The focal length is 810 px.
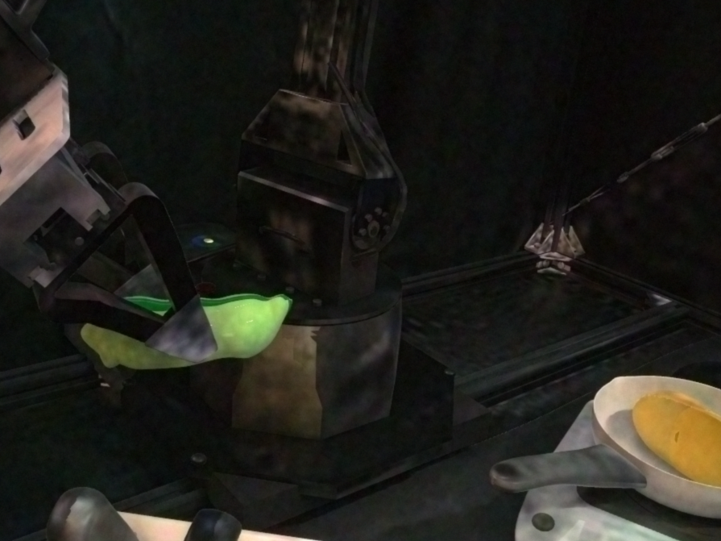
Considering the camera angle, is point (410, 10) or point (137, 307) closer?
point (137, 307)

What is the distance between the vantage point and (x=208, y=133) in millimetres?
629

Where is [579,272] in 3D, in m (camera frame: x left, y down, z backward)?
(-0.230, 0.003, -0.855)

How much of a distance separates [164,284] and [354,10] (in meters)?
0.212

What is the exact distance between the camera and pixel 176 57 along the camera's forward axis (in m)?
0.606

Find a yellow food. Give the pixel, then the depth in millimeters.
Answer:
[684,436], 466 millimeters

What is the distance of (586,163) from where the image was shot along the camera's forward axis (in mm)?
850

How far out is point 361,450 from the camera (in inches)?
18.12

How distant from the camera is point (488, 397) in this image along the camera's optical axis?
1.964 ft

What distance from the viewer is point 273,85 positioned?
64.3 centimetres

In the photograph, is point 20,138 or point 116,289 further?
point 116,289

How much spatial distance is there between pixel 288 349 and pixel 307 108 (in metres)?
0.135

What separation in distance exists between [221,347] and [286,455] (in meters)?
0.133

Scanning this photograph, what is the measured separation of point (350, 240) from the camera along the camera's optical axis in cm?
44.9

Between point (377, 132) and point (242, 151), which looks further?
point (242, 151)

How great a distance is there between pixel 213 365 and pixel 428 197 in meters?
0.338

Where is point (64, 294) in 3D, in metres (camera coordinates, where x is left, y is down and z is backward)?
(0.100, 0.008, -0.273)

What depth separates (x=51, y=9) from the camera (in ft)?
1.715
